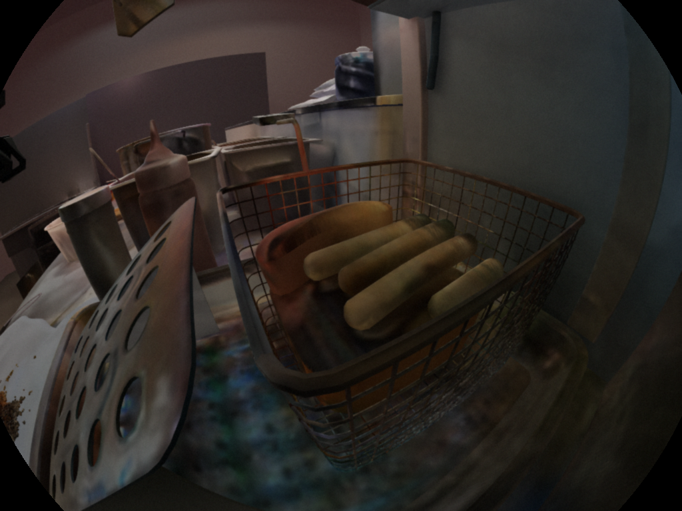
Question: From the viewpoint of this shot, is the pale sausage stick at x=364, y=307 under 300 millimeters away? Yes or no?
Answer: Yes.

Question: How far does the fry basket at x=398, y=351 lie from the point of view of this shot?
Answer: 45 millimeters.

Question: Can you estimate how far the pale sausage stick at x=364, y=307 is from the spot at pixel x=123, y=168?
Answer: 519 millimeters.

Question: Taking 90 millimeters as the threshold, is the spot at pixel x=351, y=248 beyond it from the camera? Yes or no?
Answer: Yes.

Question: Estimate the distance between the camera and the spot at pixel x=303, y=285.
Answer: 174 millimeters.

